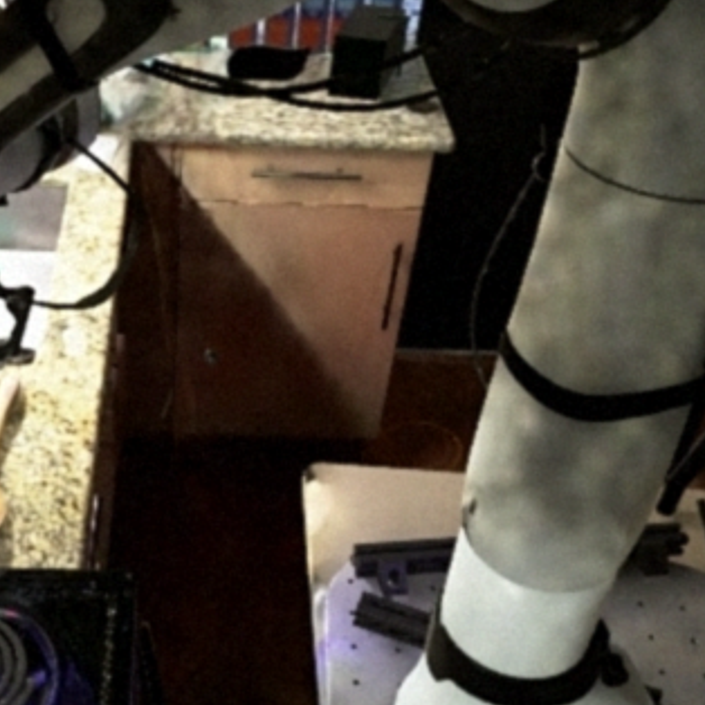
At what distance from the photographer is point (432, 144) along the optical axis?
200.3 cm

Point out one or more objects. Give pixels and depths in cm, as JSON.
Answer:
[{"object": "cabinet door", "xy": [301, 349], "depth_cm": 228.2}]

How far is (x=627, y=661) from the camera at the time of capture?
35.93 inches

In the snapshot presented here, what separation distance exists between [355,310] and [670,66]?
67.08 inches

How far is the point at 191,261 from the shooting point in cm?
212.3

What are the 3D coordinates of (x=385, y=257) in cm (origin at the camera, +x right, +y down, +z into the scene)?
(5.7, -18.5, 217.2)

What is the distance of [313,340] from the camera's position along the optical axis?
2271 millimetres

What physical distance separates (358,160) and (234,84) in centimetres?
140.3

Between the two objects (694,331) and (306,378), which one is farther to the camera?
(306,378)

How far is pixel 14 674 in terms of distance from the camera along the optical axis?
0.928m

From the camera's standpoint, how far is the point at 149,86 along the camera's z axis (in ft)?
6.801

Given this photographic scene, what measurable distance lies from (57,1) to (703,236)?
364 mm

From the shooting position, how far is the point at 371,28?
6.884ft

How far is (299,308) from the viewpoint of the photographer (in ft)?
7.285

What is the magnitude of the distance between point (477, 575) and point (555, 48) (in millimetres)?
382

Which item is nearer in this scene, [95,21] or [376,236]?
[95,21]

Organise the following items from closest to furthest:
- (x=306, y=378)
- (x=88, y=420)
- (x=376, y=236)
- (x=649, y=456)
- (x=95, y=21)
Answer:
(x=95, y=21) → (x=649, y=456) → (x=88, y=420) → (x=376, y=236) → (x=306, y=378)

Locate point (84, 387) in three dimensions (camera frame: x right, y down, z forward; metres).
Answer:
(-0.337, 0.043, 1.318)
